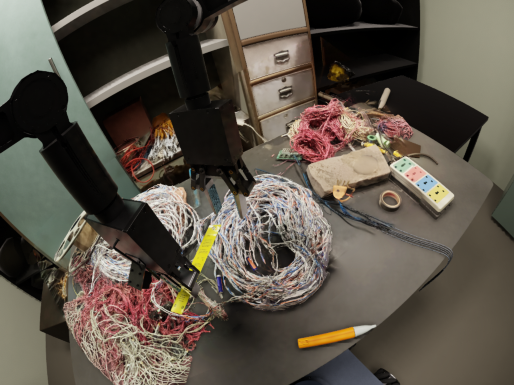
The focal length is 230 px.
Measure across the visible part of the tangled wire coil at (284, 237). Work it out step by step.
Actual size: about 28.6 cm
Opposite edges: (214, 264), (327, 222)
Size in pixels = sqrt((327 - 214)^2 + (264 - 222)^2) = 121 px
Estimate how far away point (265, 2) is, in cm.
73.0
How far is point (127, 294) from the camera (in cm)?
45.6
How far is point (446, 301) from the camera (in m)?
0.83
